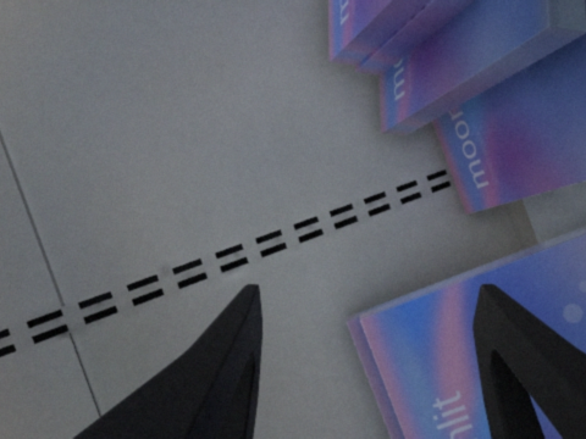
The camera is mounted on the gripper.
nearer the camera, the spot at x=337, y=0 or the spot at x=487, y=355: the spot at x=487, y=355
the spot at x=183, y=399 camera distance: 8.1 centimetres
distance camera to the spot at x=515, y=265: 29.2 centimetres
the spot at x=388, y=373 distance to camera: 29.9 centimetres
